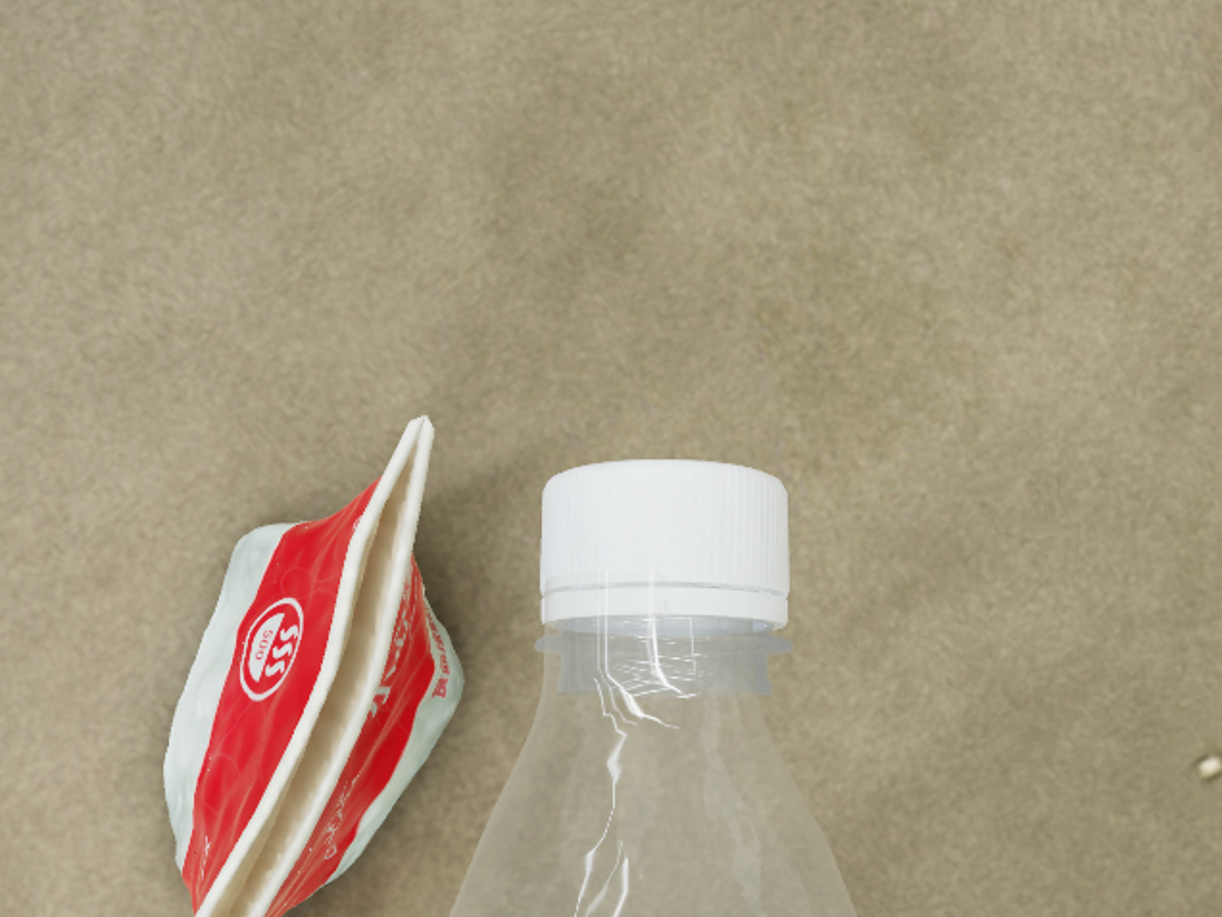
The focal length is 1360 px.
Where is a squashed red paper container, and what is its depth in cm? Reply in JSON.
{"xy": [252, 794], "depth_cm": 36.5}
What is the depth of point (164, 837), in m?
0.427
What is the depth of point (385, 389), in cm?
43.8
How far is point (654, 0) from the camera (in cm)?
45.0
